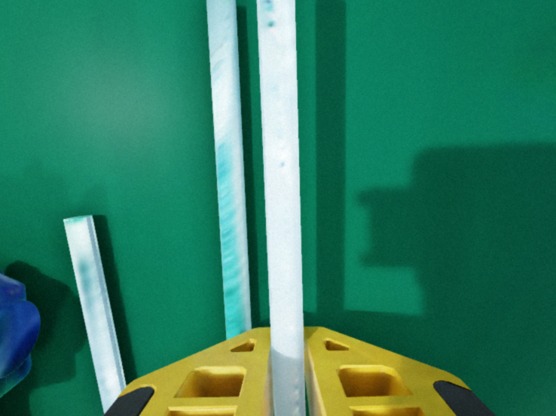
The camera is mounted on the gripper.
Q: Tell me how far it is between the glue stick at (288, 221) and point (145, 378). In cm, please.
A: 4.0
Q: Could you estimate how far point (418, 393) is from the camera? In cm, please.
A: 6.0
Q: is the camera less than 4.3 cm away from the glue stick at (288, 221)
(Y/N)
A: N.
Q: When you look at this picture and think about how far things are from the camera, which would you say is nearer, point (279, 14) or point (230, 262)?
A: point (279, 14)
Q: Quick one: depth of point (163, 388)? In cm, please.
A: 6.3
